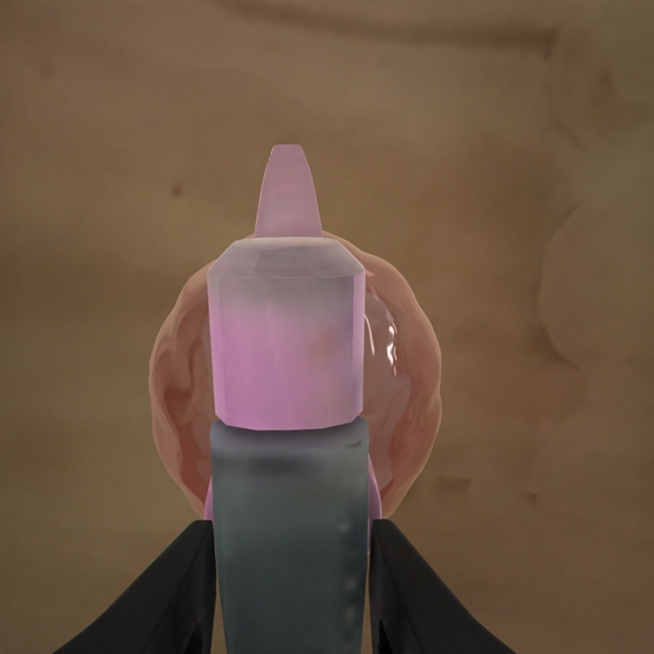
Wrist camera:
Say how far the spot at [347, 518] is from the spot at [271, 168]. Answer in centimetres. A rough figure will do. about 7cm
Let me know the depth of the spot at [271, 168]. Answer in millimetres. about 109mm
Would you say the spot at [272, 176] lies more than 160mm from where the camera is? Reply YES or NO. NO
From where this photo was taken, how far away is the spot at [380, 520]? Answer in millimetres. about 103mm
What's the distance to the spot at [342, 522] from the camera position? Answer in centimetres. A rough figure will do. about 6cm
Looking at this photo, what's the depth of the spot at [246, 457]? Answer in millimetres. about 56mm
